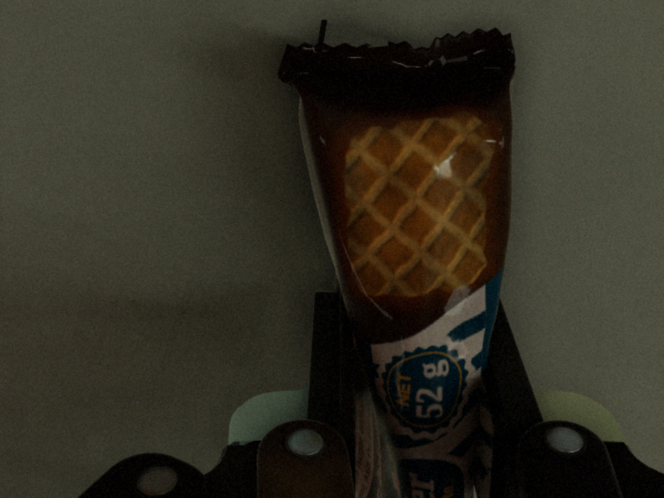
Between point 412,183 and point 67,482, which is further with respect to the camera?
point 67,482

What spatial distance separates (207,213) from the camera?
5.86 inches

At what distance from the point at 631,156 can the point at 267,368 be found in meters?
0.085

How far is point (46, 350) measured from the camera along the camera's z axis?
0.165 m

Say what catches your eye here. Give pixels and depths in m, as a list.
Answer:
- snack packet (393, 117): 0.110 m

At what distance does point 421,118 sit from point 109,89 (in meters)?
0.059

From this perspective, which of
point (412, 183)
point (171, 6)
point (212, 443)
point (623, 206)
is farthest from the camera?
point (212, 443)

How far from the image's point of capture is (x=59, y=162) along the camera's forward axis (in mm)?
143

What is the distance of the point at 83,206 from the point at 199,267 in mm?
25

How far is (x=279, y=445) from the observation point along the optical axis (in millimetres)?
102

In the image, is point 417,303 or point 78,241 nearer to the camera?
point 417,303

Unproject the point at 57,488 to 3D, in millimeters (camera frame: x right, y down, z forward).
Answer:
(-66, 58, 187)

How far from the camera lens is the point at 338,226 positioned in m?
0.112

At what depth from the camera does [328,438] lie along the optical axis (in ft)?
0.338

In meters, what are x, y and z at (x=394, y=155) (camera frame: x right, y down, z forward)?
(0.009, -0.013, 0.108)

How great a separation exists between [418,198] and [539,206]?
0.160 ft

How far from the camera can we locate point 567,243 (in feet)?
0.503

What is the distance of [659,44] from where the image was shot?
5.25 inches
